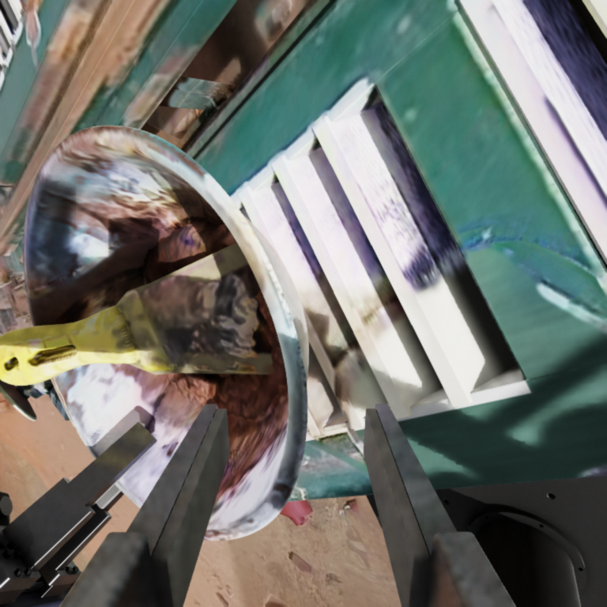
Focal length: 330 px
[request] If I'm the end effector, what's the offset to point [453, 479] from my fingertips?
[reply] right: 10.7cm, down: 11.1cm, forward: 9.6cm
[request] Could you work out how far sideways the hand has to go to line up with the yellow handled putty knife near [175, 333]?
[reply] left: 7.7cm
[request] gripper to point [77, 281] move?? left right up down fwd back
[reply] left: 15.6cm, up: 2.3cm, forward: 13.2cm
[request] Which direction and how far sideways to align the fingertips with point [406, 235]?
[reply] right: 7.3cm
[request] in gripper-cam coordinates, is point [406, 235] an up move or a down move?
[reply] up
[request] Approach-axis distance from fingertips to the yellow handled putty knife, please.
[reply] ~9.8cm
